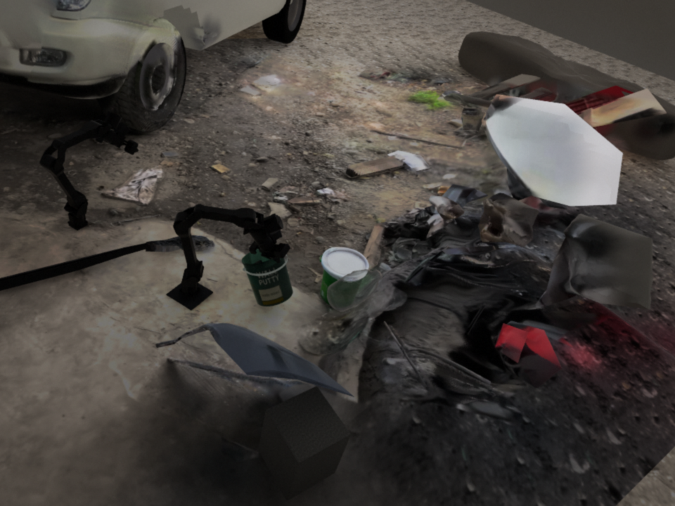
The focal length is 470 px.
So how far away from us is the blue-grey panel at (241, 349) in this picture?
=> 1.36 meters
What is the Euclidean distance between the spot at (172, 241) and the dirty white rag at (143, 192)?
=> 0.55 meters
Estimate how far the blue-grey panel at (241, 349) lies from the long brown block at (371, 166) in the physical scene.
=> 2.23 meters
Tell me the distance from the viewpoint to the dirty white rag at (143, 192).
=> 2.55 meters
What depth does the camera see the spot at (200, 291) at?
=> 2.03 meters
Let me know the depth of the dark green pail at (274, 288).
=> 1.95 meters
